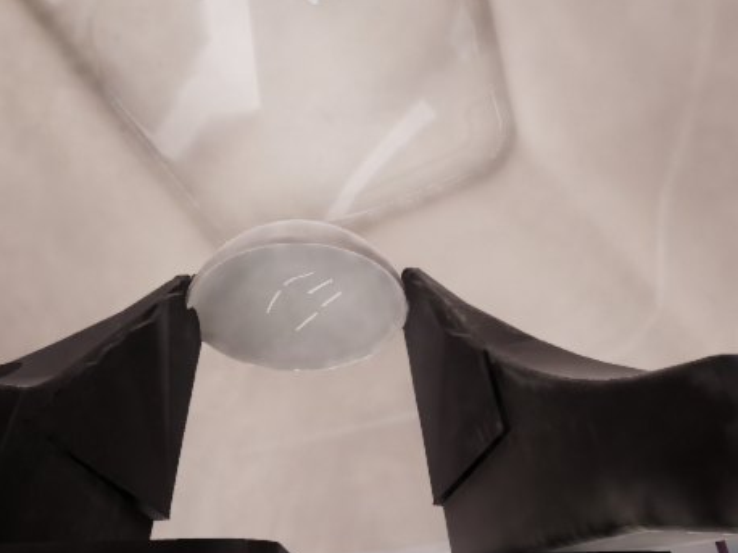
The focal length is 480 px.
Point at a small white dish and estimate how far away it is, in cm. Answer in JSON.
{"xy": [308, 279], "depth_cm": 16.1}
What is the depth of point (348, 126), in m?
0.249
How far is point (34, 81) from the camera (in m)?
0.203
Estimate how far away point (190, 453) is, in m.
0.210
